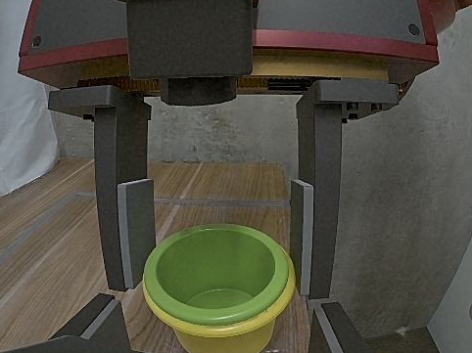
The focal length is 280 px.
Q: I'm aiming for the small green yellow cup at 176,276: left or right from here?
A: left
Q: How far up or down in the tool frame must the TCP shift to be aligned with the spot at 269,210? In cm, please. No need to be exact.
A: down 5
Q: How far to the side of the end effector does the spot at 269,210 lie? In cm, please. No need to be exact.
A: right 5
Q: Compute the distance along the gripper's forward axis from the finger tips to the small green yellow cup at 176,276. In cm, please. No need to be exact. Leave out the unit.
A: 2
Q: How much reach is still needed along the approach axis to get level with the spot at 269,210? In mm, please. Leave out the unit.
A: 421
